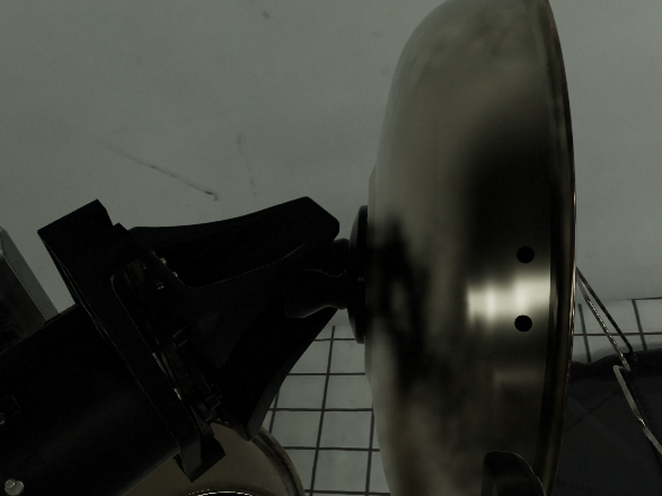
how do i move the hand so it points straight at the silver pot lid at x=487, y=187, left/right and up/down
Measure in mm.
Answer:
left: 15 and up: 50
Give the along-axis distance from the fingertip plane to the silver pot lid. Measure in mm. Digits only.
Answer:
44
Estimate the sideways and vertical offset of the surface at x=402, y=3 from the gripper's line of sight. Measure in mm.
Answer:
left: 13 and up: 122
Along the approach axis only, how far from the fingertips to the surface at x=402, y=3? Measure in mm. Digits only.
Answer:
323
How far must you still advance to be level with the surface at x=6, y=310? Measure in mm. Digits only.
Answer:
119
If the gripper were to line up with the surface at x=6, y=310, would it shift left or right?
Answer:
left
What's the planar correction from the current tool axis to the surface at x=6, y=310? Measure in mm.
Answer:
left: 179 and down: 11
